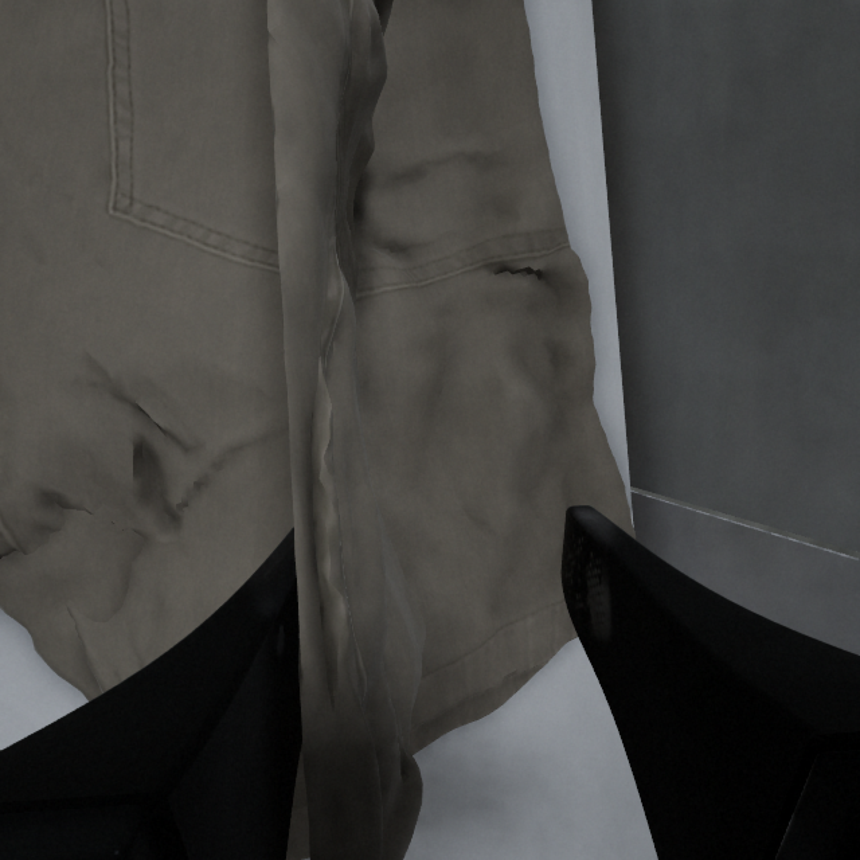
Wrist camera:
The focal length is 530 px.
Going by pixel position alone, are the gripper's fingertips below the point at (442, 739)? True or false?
False.
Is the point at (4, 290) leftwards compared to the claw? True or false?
True.
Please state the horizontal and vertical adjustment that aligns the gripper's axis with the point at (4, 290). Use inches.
5.4 inches left; 1.7 inches up.
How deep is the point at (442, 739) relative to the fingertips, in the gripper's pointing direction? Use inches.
About 2.7 inches.
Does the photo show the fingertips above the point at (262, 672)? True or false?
True.
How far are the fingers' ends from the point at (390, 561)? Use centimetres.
About 6.7 centimetres.
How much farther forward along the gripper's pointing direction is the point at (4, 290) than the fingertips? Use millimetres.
About 83 millimetres.
